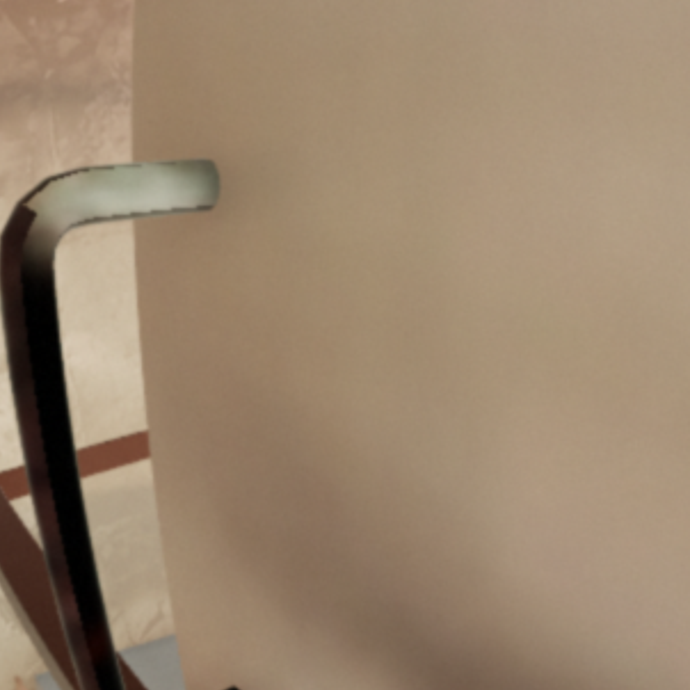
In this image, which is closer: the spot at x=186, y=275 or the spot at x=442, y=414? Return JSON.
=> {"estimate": "spot at x=442, y=414"}
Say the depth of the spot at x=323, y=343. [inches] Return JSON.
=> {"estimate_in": 3.5}
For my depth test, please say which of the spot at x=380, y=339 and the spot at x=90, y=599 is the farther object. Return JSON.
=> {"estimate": "spot at x=90, y=599"}
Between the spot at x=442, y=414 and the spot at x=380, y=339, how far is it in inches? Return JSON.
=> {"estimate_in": 0.5}
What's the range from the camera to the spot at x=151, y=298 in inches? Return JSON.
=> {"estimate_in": 5.0}
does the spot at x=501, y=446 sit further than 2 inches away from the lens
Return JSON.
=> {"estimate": true}
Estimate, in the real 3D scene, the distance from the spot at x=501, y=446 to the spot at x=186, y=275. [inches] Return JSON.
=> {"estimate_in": 2.6}
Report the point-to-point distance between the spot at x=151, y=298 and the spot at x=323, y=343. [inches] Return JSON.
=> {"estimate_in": 2.0}
